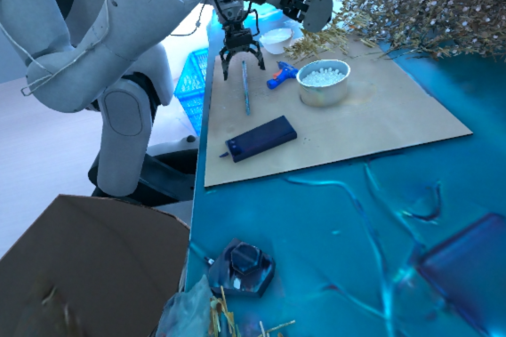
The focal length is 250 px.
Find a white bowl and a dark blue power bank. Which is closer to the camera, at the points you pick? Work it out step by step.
White bowl: pixel (274, 39), depth ≈ 91.3 cm
Dark blue power bank: pixel (236, 145), depth ≈ 55.8 cm
Depths: 55.8 < 91.3
Closer to the camera: dark blue power bank
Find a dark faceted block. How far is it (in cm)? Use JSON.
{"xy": [236, 266], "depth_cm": 35.3}
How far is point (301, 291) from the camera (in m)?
0.356
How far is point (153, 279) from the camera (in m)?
0.913
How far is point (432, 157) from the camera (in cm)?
46.1
